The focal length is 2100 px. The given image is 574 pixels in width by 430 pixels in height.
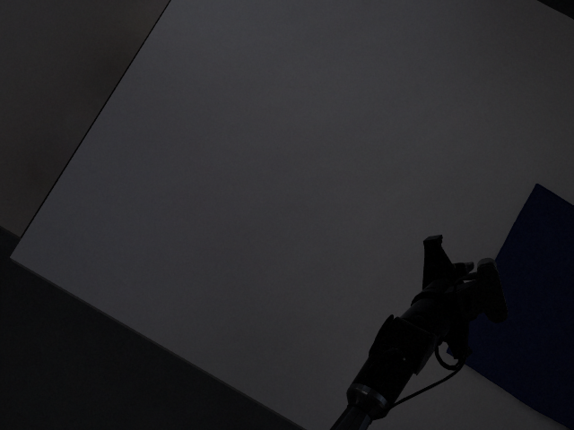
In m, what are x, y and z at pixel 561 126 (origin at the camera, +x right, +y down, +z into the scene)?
(0.403, -0.129, 3.080)

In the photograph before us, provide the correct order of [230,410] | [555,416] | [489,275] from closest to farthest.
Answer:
1. [489,275]
2. [555,416]
3. [230,410]

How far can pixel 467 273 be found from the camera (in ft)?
9.016

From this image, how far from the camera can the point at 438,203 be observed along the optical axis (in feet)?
10.037

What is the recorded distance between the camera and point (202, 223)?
3.076 metres

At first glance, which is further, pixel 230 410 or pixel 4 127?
pixel 230 410

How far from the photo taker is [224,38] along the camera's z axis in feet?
10.357

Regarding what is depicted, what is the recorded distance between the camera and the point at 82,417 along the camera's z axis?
148.77 inches

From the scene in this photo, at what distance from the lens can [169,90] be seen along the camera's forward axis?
3.139 metres

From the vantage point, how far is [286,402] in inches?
117.73

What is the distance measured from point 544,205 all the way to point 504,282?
130 millimetres

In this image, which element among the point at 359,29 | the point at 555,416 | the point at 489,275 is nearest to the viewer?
the point at 489,275

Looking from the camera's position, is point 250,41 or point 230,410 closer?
point 250,41

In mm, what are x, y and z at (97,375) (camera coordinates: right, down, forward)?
(-343, 291, 3799)

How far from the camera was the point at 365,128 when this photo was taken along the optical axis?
3.100 metres

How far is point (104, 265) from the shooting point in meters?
3.068

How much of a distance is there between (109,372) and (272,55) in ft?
2.919

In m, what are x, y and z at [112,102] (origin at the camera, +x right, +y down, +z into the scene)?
(-0.260, -0.168, 3.140)

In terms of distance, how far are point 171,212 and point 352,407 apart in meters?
0.644

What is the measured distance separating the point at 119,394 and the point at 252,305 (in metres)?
0.815

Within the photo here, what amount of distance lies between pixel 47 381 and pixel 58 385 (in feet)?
0.076

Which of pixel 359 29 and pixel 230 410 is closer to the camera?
pixel 359 29

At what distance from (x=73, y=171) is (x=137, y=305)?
0.755 ft
